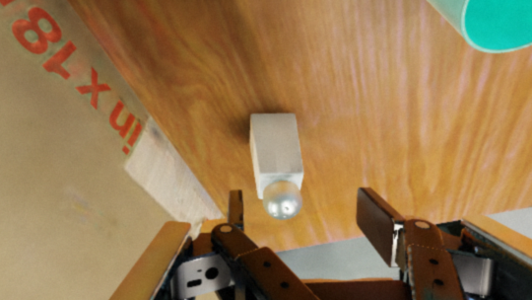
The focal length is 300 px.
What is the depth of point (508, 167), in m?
0.283
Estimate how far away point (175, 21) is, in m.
0.183
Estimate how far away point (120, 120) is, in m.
0.237
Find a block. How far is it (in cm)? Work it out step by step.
Location: (265, 141)
Endpoints: (254, 169), (302, 161)
Apparent size = sqrt((302 - 254)^2 + (169 - 161)^2) = 49 px
Real size: about 3.4 cm
Distance from the camera = focal length * real size / apparent size = 300 * 3.4 / 49 = 20.8 cm
